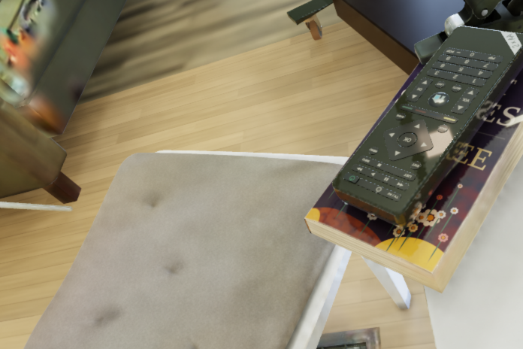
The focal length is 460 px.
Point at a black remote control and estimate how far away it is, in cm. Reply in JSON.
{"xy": [375, 171], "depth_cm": 28.6}
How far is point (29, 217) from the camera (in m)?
1.64
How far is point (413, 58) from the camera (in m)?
1.09
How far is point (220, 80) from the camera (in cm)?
171.7
